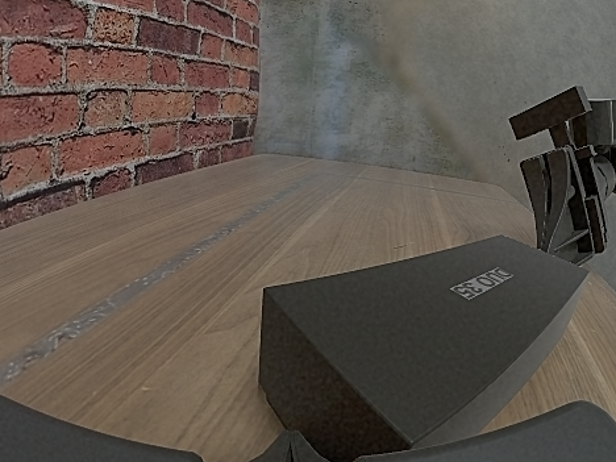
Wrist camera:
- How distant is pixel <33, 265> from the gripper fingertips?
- 0.286 m.
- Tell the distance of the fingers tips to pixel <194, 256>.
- 0.221 m.
